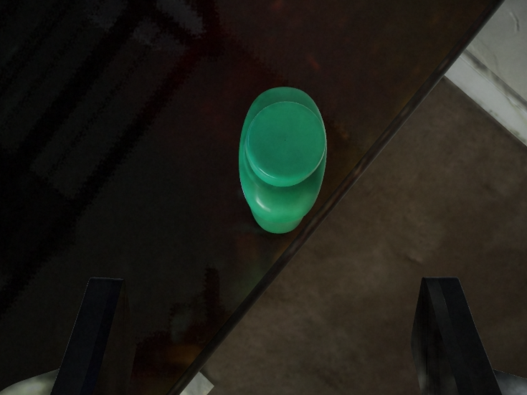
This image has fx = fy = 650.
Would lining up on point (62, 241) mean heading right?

no

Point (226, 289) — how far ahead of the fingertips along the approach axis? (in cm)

approximately 9.5 cm

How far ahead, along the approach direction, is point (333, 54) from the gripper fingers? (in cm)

approximately 15.6 cm

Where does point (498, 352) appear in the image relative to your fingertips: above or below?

below

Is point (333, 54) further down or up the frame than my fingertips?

up

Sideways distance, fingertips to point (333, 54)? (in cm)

right by 2.7 cm

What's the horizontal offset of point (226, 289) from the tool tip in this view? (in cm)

left by 1.7 cm

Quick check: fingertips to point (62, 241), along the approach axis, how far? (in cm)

approximately 10.8 cm

